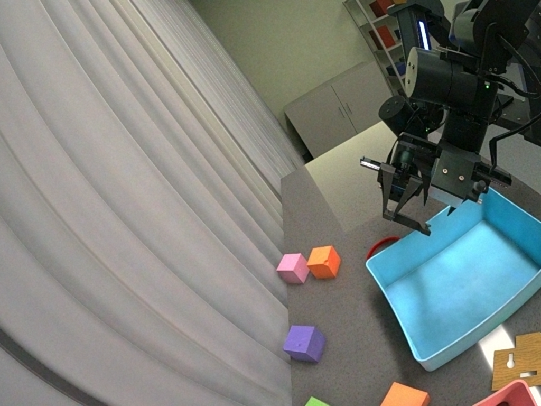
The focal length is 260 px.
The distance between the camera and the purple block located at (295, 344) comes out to 48.3cm.
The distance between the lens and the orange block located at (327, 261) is 63.7cm.
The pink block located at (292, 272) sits 68.3cm from the camera.
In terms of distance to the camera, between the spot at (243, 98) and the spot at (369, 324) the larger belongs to the spot at (243, 98).
